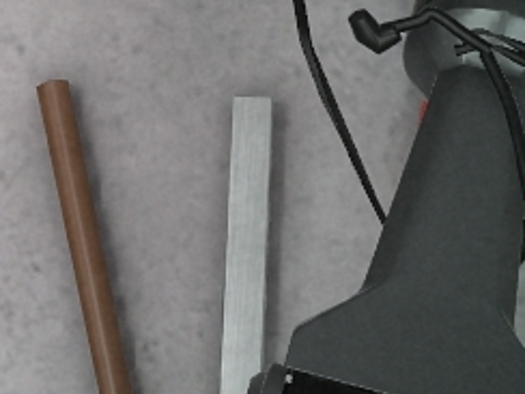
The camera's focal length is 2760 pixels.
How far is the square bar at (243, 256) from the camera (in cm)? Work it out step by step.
Physical size ≈ 1.8 cm
Endpoints: (224, 256), (266, 258)
Size in the image = √((266 − 224)² + (258 − 256)²) = 42 px
Distance = focal length × physical size ÷ size in the image = 2760 × 1.8 ÷ 42 = 118.3 cm
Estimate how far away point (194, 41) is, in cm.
120.2
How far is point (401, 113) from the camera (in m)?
1.187
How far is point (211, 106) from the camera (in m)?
1.193
